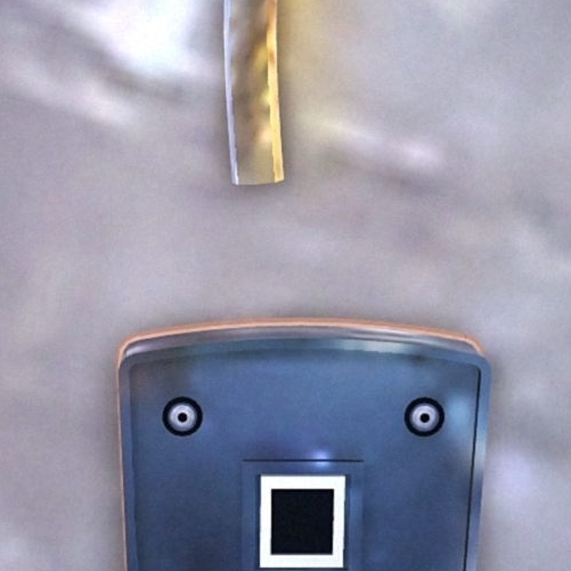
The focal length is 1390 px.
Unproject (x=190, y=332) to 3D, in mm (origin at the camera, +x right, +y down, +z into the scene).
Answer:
(-15, 8, 223)

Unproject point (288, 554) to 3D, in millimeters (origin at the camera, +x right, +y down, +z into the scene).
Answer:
(1, 43, 221)

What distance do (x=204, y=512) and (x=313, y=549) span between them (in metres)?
0.019

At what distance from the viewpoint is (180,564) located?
0.726 feet

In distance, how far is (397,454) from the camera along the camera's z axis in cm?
22.0

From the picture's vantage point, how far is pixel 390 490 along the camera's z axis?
221 millimetres

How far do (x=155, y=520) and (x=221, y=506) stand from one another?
0.011 meters

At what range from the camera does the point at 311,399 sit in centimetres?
21.8

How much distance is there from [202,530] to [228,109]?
0.066m

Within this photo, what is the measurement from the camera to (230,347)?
0.214m

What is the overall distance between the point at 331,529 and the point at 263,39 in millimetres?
77

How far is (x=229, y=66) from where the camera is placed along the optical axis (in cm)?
21.1

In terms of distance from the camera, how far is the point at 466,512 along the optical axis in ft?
0.730

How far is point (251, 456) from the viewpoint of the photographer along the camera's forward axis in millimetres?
219

